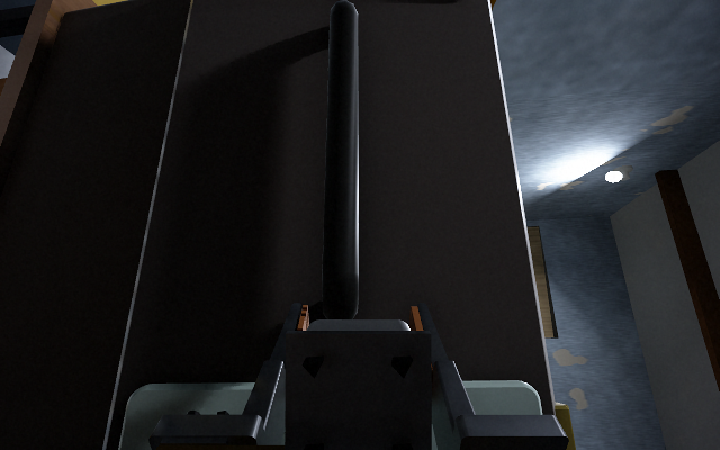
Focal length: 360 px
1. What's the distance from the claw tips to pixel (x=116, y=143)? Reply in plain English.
The gap from the gripper tips to pixel (x=116, y=143) is around 278 mm.
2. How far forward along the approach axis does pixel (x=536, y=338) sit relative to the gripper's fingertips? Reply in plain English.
Only counting the approach direction, pixel (x=536, y=338) is forward of the fingertip plane by 17 mm.
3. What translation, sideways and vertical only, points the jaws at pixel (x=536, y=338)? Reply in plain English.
Relative to where the gripper currently aims, pixel (x=536, y=338) lies 91 mm to the right and 25 mm down.
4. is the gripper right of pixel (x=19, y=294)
Yes
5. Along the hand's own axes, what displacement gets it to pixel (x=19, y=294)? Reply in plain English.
Using the gripper's own axes, the move from the fingertips to pixel (x=19, y=294) is 258 mm to the left, 54 mm down and 101 mm forward.
